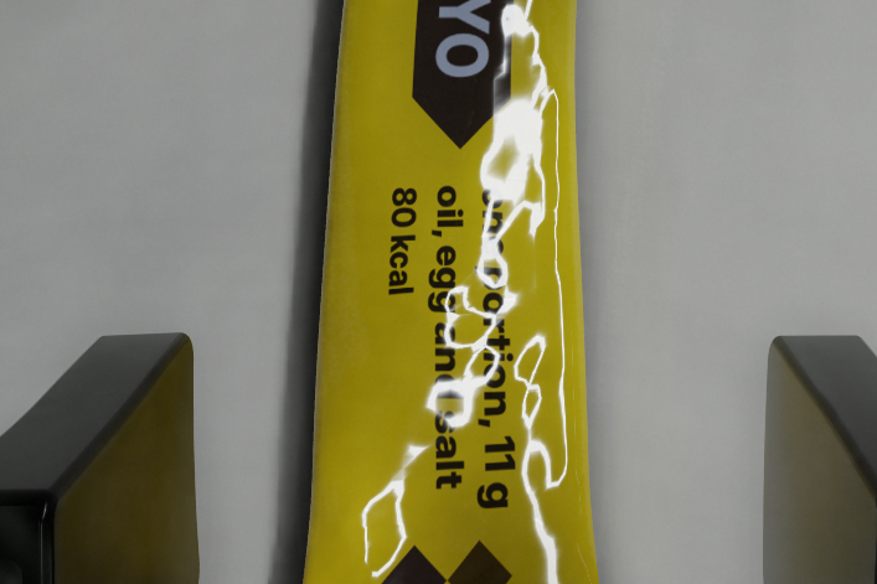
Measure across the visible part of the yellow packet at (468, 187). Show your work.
True span ≈ 2.7 cm
Endpoints: (328, 187), (578, 187)
Span in pixels = 578 - 328 = 250 px
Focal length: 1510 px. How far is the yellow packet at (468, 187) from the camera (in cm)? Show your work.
Depth = focal length * true span / span in pixels = 1510 * 2.7 / 250 = 16.3 cm
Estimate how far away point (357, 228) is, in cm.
15.8
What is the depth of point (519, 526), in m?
0.148
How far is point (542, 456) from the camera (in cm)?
15.1
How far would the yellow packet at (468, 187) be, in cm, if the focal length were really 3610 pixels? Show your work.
Depth = focal length * true span / span in pixels = 3610 * 2.7 / 250 = 39.0 cm
